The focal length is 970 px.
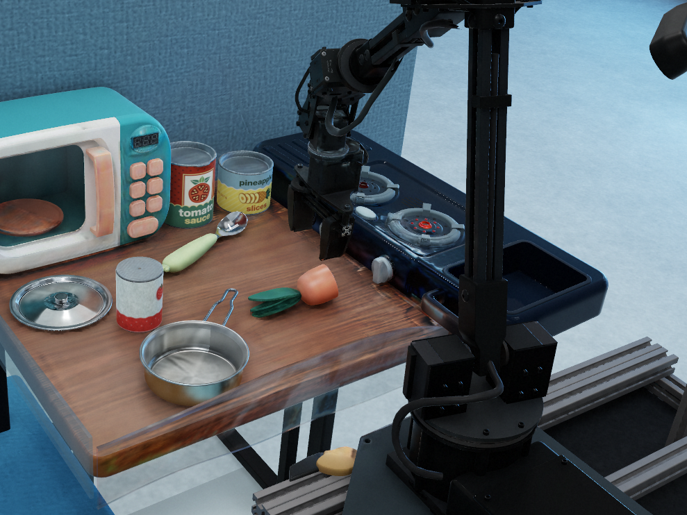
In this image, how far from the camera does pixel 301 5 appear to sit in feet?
3.966

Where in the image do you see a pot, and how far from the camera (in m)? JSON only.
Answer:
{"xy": [192, 345], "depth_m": 0.924}

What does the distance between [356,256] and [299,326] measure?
0.153 m

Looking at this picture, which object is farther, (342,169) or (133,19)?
(133,19)

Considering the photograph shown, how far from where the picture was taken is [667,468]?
2.676 feet

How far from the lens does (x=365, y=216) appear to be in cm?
110.5

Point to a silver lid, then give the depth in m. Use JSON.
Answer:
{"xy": [64, 296], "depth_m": 0.961}

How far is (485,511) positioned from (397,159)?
2.166 feet

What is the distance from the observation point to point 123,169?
3.363 ft

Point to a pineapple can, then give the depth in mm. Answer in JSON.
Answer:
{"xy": [233, 187], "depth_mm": 1149}

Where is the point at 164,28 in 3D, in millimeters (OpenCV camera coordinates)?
(-205, -262, 1102)

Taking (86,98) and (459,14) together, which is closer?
(459,14)

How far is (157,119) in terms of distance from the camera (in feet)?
3.786

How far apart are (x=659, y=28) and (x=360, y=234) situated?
1.567 feet

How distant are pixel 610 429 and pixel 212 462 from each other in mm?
1021

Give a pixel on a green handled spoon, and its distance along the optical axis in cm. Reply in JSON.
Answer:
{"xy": [188, 256], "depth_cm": 104.3}

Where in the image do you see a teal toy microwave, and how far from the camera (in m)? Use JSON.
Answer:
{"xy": [54, 172], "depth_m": 0.986}

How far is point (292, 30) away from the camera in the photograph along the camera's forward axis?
1218 millimetres

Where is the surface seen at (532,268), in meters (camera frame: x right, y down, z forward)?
(0.213, 0.012, 1.098)

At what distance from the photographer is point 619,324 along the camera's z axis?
234.5 centimetres

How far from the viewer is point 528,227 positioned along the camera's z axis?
107.46 inches

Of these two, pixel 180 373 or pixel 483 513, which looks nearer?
pixel 483 513
